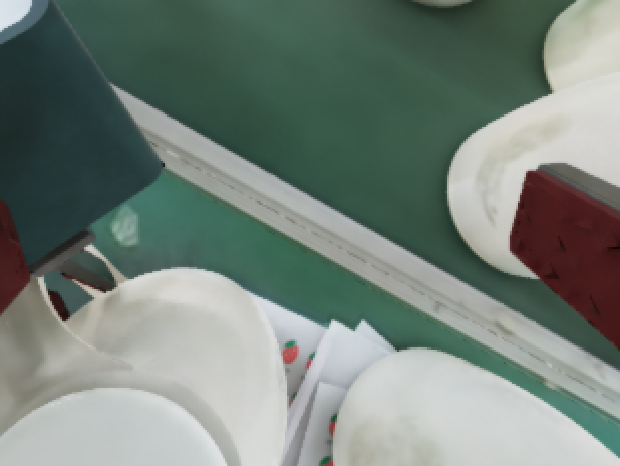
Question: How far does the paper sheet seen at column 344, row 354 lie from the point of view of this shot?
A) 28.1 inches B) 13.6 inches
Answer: B)

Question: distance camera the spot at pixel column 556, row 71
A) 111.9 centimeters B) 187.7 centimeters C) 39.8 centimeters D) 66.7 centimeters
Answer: C)

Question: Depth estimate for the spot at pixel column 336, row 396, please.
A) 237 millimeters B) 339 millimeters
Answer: B)

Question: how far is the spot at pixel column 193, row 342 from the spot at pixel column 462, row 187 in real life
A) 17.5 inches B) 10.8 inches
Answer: B)

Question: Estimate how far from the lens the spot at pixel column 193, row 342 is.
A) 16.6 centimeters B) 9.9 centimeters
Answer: A)

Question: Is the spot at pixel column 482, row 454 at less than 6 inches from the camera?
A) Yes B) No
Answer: B)

